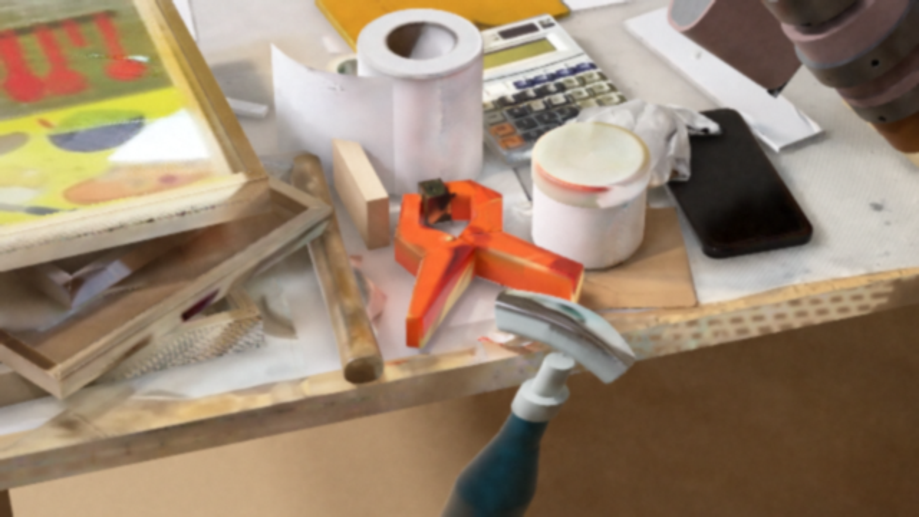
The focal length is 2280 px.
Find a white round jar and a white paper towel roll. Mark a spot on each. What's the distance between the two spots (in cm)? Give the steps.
White round jar: at (598, 234), depth ≈ 143.2 cm
White paper towel roll: at (407, 82), depth ≈ 146.1 cm
Gap in the image plane ≈ 15.5 cm
Depth gap = 146.1 − 143.2 = 2.9 cm
Straight-line distance = √(gap in the image plane² + depth gap²) = √(15.5² + 2.9²) = 15.8 cm
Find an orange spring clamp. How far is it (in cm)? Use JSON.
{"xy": [448, 256], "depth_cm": 142.3}
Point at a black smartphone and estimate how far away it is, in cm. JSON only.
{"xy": [740, 208], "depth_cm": 149.0}
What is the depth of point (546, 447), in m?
2.299
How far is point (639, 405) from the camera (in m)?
2.348
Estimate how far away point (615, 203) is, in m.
1.418
